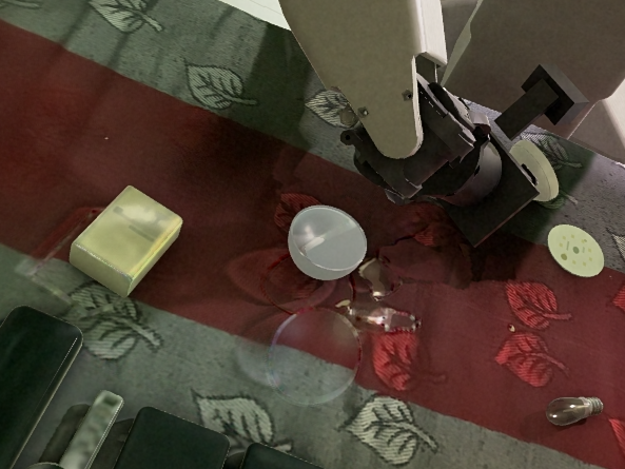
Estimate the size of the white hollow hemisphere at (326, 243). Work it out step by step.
Actual size ≈ 6.0 cm
Endpoints: (297, 214), (352, 269)
Size in pixels = √((352 − 297)² + (269 − 214)²) = 78 px
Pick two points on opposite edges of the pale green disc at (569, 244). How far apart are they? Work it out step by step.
Actual size ≈ 5.6 cm
Endpoints: (553, 228), (598, 273)
Size in pixels = √((598 − 553)² + (273 − 228)²) = 64 px
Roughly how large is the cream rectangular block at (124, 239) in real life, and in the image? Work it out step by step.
Actual size ≈ 7.0 cm
Endpoints: (92, 278), (157, 202)
Size in pixels = √((157 − 92)² + (278 − 202)²) = 100 px
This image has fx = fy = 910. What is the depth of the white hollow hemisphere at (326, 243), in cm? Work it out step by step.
Depth = focal length × actual size ÷ size in pixels = 910 × 6.0 ÷ 78 = 70.0 cm
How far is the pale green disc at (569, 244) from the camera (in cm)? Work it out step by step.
Depth = focal length × actual size ÷ size in pixels = 910 × 5.6 ÷ 64 = 79.6 cm
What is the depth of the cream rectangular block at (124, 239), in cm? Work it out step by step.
Depth = focal length × actual size ÷ size in pixels = 910 × 7.0 ÷ 100 = 63.7 cm
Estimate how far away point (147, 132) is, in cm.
72.0
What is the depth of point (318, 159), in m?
0.766
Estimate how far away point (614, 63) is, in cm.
100.7
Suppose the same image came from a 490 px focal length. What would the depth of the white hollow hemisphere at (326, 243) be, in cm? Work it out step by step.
Depth = focal length × actual size ÷ size in pixels = 490 × 6.0 ÷ 78 = 37.7 cm
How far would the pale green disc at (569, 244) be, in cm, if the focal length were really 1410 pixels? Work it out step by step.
Depth = focal length × actual size ÷ size in pixels = 1410 × 5.6 ÷ 64 = 123.4 cm
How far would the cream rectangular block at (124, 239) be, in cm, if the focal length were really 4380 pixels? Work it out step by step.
Depth = focal length × actual size ÷ size in pixels = 4380 × 7.0 ÷ 100 = 306.6 cm
